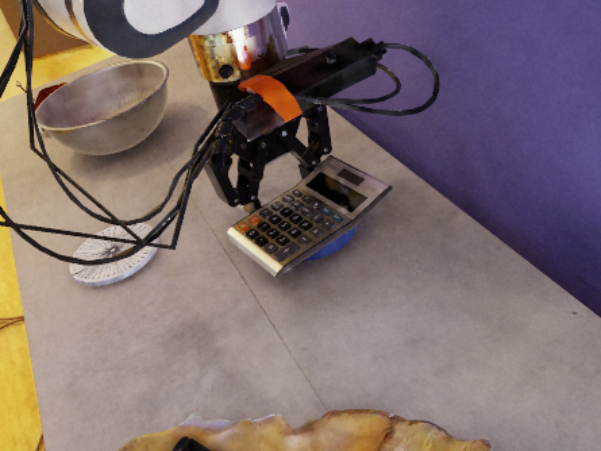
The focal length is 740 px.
<question>Which one's nearer, the calculator at pixel (x=295, y=219) or the silver bowl at pixel (x=93, y=128)?</question>
<answer>The calculator is the nearer one.</answer>
<question>Which one's nearer, the spot at (x=242, y=101) or the spot at (x=60, y=80)?</question>
<answer>The spot at (x=242, y=101) is the nearer one.</answer>
<question>Which one's nearer, the spot at (x=93, y=4) or the spot at (x=395, y=230)?</question>
<answer>The spot at (x=93, y=4) is the nearer one.</answer>
<question>Which one's nearer, the spot at (x=596, y=257) or the spot at (x=142, y=66)?</question>
<answer>The spot at (x=596, y=257) is the nearer one.</answer>
